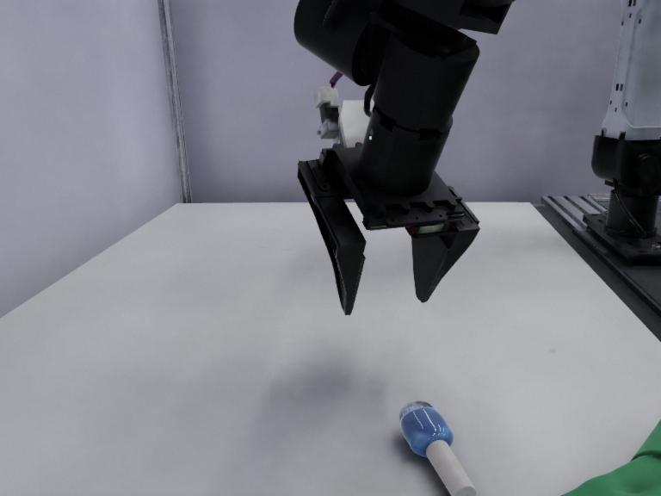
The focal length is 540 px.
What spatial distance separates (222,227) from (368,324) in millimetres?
452

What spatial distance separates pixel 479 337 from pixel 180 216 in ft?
2.210

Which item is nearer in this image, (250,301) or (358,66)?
(358,66)

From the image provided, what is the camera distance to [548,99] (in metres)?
1.044

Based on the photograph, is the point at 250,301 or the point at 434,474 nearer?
the point at 434,474

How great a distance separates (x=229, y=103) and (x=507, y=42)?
556 millimetres

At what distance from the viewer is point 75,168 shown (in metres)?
0.787

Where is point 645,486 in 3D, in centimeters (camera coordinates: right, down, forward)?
(18.2, 13.8, 31.3)

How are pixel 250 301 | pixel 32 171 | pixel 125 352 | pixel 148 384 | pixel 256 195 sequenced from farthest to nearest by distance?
pixel 256 195
pixel 32 171
pixel 250 301
pixel 125 352
pixel 148 384

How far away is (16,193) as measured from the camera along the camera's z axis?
0.665 metres

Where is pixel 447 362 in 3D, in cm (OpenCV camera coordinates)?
(10.8, 10.7, 50.4)

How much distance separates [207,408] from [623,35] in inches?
27.24

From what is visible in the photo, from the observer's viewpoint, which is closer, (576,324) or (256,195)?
(576,324)

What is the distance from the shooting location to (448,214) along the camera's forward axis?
1.324 ft

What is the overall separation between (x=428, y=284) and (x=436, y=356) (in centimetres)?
10.1

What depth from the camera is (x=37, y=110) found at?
2.308 feet

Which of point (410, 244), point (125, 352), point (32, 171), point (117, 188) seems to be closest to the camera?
point (125, 352)

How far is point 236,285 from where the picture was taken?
700 mm

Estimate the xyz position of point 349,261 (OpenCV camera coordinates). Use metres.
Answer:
(0.013, 0.010, 0.389)

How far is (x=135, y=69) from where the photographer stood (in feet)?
3.179

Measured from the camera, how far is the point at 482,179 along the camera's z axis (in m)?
1.104

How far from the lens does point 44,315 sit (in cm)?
63.4

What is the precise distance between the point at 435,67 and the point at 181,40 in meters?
0.902
